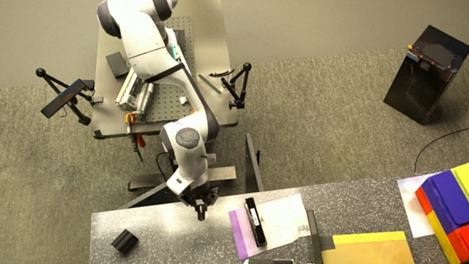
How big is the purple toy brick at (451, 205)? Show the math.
Actual span ≈ 18.5 cm
Edges: (435, 174), (462, 227)
Span in the image = √((462 − 435)² + (227 − 174)²) = 59 px
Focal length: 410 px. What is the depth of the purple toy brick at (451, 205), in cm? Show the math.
Distance from the camera = focal length × actual span / span in the image = 410 × 18.5 / 59 = 128.6 cm
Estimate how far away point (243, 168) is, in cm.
249.4
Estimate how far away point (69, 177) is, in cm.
244.9
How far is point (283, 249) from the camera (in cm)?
140.0
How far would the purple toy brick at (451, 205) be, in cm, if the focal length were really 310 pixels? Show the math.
Distance from the camera = focal length × actual span / span in the image = 310 × 18.5 / 59 = 97.2 cm
